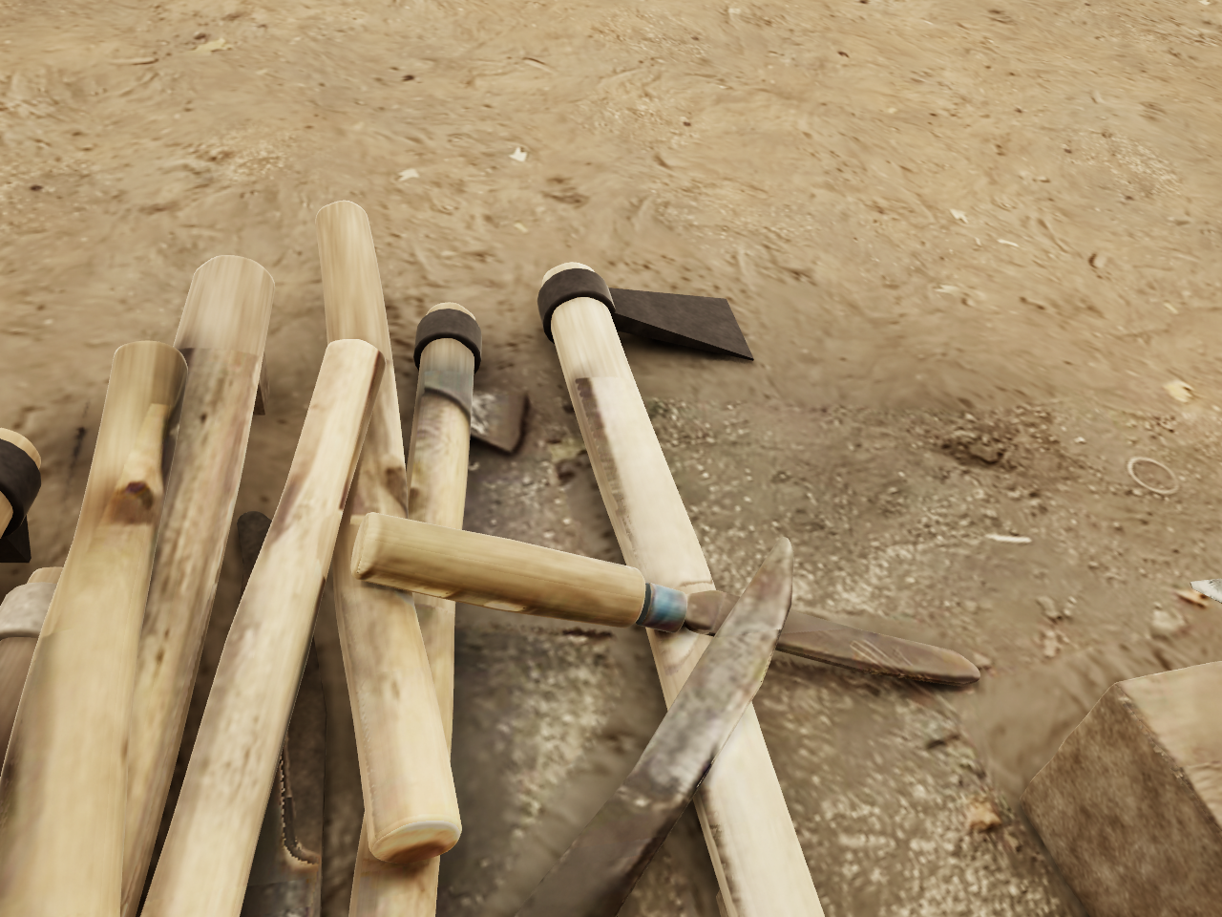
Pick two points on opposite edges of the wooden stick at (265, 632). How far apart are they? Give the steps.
Physical size: about 3.6 cm
Opposite edges: (232, 622), (310, 646)
Size in the image = sqrt((310 - 232)^2 + (646 - 622)^2) = 82 px
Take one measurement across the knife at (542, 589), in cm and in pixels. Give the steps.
Physical size: about 3.3 cm
Opposite edges: (538, 615), (551, 549)
Size in the image = sqrt((551 - 538)^2 + (615 - 549)^2) = 67 px
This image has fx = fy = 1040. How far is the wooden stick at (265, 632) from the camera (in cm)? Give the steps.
Depth = focal length * physical size / size in the image = 1040 * 3.6 / 82 = 45.7 cm
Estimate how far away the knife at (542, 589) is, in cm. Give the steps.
Depth = focal length * physical size / size in the image = 1040 * 3.3 / 67 = 51.2 cm
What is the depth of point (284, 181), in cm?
89.1
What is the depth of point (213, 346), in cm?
61.5
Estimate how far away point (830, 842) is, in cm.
52.4
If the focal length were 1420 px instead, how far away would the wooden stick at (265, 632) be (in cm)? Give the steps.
Depth = focal length * physical size / size in the image = 1420 * 3.6 / 82 = 62.3 cm
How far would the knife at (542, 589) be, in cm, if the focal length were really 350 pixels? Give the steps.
Depth = focal length * physical size / size in the image = 350 * 3.3 / 67 = 17.2 cm
